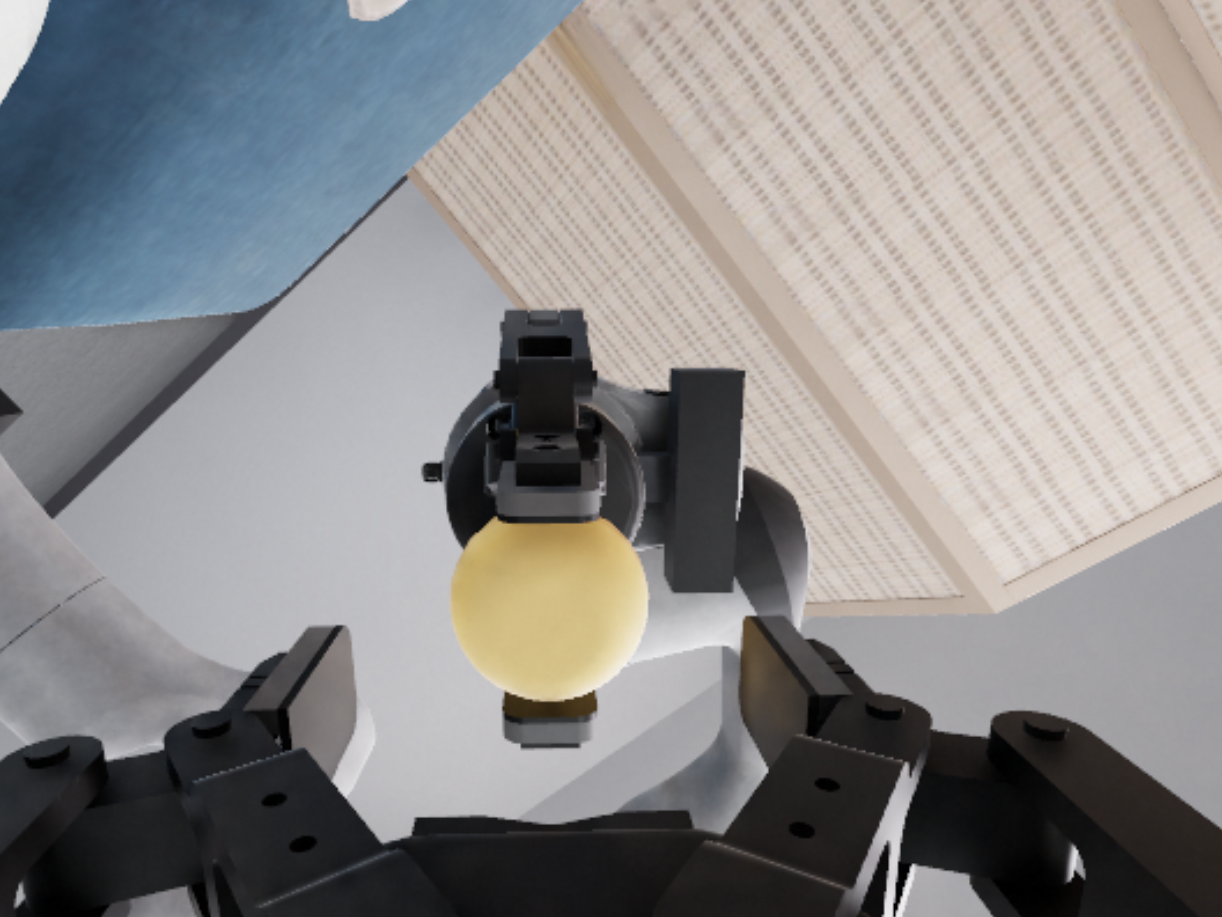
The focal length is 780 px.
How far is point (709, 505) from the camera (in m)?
0.32
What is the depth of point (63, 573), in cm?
52.2
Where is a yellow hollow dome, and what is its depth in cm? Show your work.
Pixel: (535, 621)
Edge pixels: (449, 607), (647, 611)
Size in pixels = √((647 - 449)² + (611 - 607)²) = 198 px
Physical size ≈ 4.4 cm
Distance = focal length × physical size / size in pixels = 780 × 4.4 / 198 = 17.3 cm
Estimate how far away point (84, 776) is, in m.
0.10
